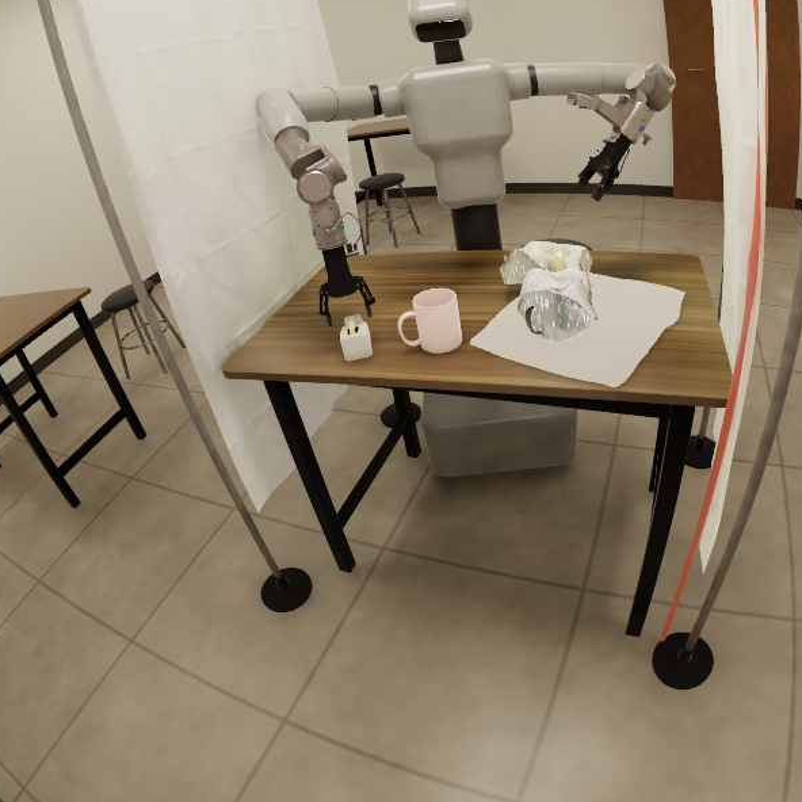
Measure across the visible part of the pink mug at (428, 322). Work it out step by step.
Actual size ≈ 11.8 cm
Edge pixels: (424, 291), (432, 351)
Size in the image = √((432 − 424)² + (351 − 291)²) = 61 px
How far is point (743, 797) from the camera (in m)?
0.829
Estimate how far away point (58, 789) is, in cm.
108.1
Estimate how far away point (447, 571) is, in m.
1.527
